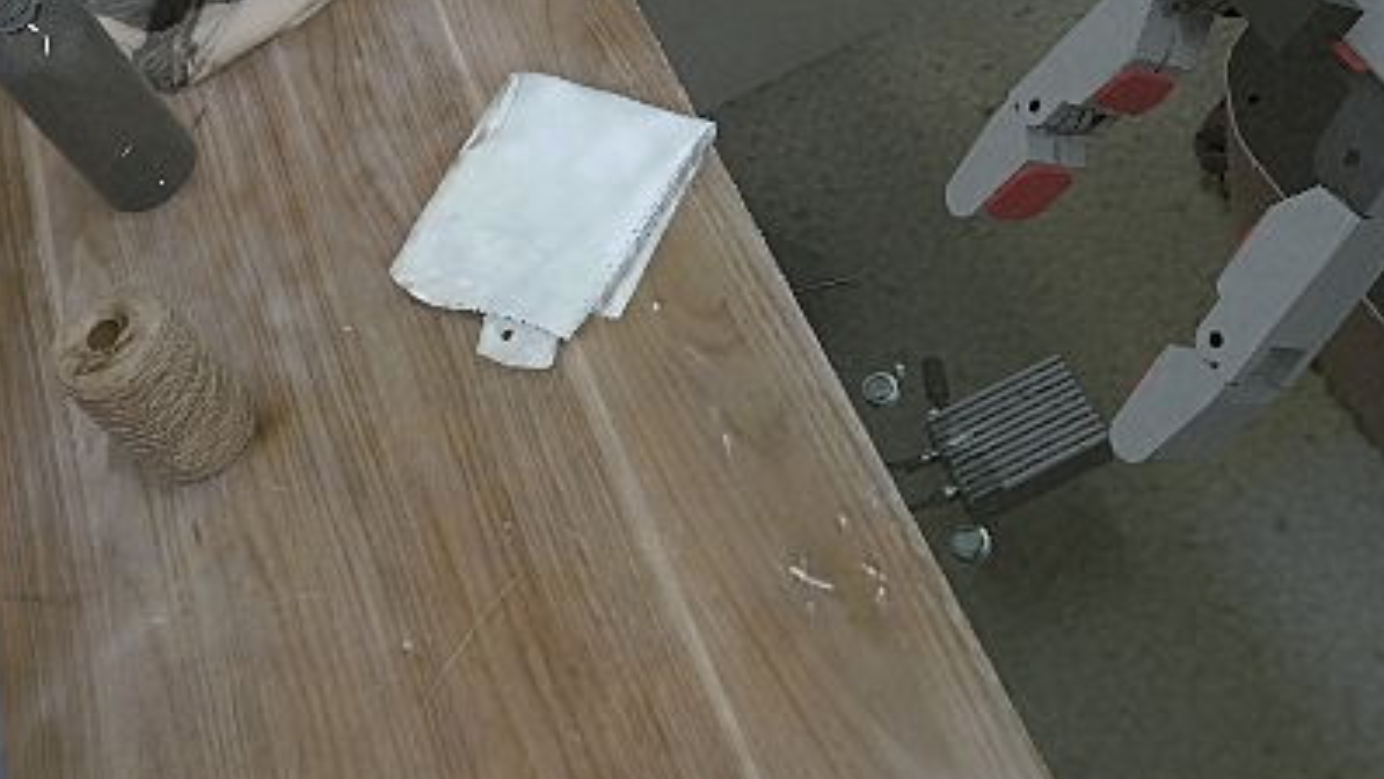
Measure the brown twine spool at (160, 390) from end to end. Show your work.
Real span: about 12.1 cm
Edges: (80, 304), (232, 468)
Apparent span = sqrt((232 - 80)^2 + (468 - 304)^2) = 224 px
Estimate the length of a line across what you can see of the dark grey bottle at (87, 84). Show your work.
Real span: about 6.5 cm
Edges: (38, 129), (124, 52)
Apparent span = sqrt((124 - 38)^2 + (129 - 52)^2) = 115 px
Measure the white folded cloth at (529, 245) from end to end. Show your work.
Real span: about 16.5 cm
Edges: (476, 347), (610, 94)
Apparent span = sqrt((610 - 476)^2 + (347 - 94)^2) = 286 px
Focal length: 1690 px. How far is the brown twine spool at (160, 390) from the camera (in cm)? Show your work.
Distance from the camera = focal length * real span / apparent span = 1690 * 12.1 / 224 = 91.3 cm
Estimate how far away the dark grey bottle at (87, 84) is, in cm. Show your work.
Distance from the camera = focal length * real span / apparent span = 1690 * 6.5 / 115 = 95.5 cm
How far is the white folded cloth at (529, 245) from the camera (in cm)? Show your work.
Distance from the camera = focal length * real span / apparent span = 1690 * 16.5 / 286 = 97.5 cm
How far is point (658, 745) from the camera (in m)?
0.742
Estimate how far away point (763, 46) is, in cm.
206.0
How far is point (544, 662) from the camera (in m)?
0.782
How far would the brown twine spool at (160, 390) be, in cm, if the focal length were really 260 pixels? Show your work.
Distance from the camera = focal length * real span / apparent span = 260 * 12.1 / 224 = 14.0 cm
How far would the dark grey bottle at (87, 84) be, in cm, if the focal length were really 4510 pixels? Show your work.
Distance from the camera = focal length * real span / apparent span = 4510 * 6.5 / 115 = 254.9 cm
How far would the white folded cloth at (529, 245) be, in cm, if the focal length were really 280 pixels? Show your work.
Distance from the camera = focal length * real span / apparent span = 280 * 16.5 / 286 = 16.2 cm
